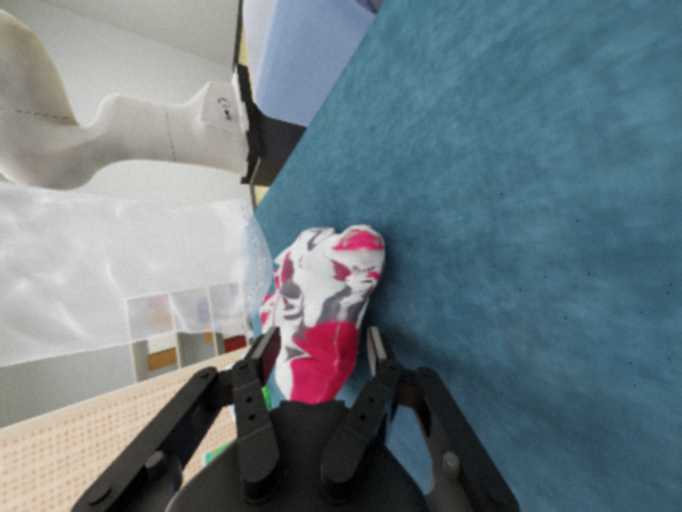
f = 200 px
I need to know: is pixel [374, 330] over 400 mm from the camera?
no
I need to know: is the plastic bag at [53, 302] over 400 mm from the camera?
no
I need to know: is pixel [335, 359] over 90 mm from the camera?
yes
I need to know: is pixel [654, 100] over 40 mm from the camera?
yes
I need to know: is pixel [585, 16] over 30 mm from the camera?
yes
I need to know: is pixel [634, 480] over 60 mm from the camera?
yes
